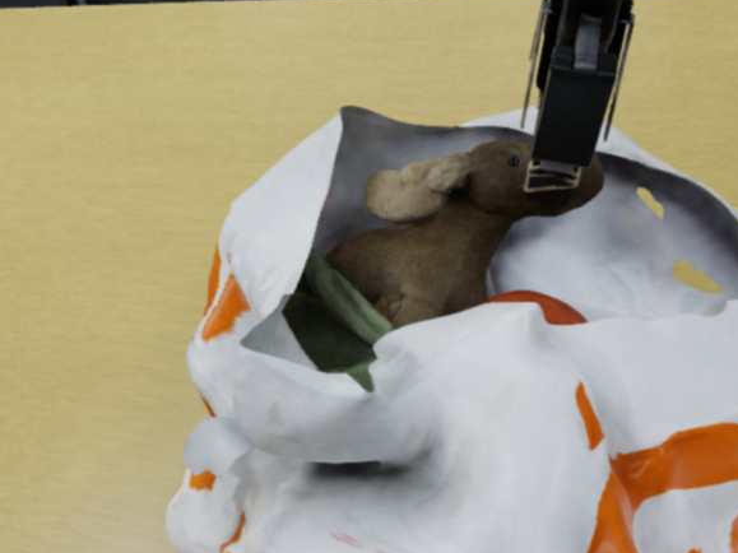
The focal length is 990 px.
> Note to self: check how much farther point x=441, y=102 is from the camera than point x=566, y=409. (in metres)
About 0.431 metres further away.
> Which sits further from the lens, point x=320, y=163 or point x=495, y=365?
point x=320, y=163
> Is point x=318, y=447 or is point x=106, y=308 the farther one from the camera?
Farther: point x=106, y=308
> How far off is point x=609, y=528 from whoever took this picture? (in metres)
Around 0.387 metres.
